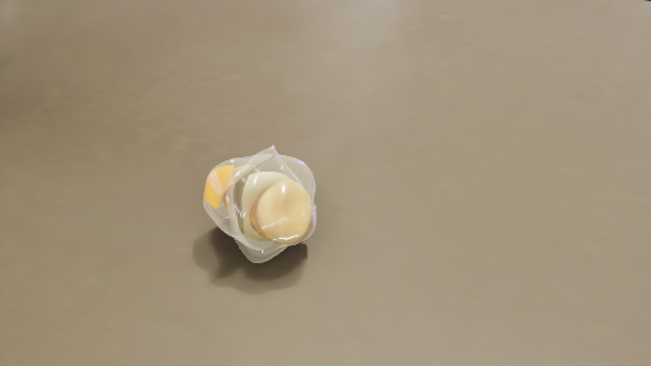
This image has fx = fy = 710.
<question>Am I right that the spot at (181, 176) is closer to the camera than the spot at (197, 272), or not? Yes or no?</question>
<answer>no</answer>
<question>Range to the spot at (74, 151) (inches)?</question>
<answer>It's roughly 12 inches from the lens.</answer>
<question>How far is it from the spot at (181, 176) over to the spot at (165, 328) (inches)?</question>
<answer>4 inches or so.</answer>
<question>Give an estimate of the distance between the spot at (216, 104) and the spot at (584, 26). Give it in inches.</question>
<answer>About 11 inches, straight-line.</answer>
